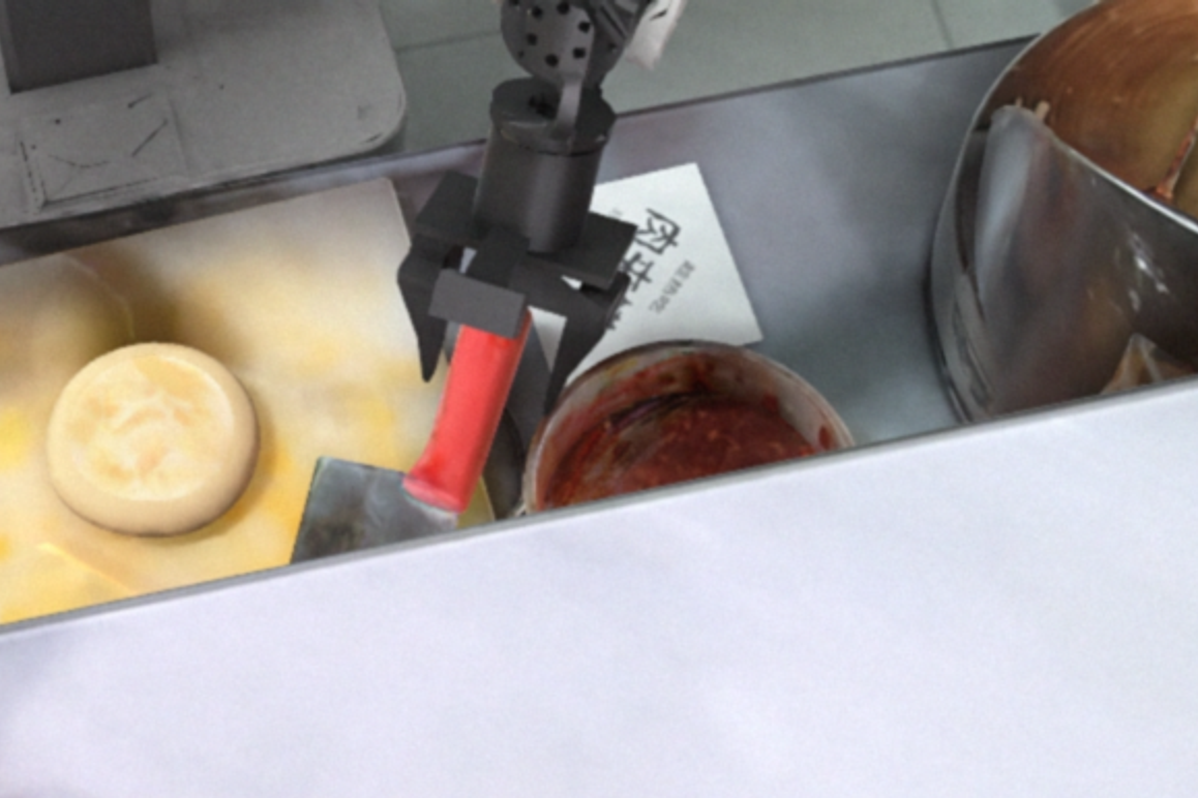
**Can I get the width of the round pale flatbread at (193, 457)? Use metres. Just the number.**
0.11

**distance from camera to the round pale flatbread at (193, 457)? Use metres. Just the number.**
1.53

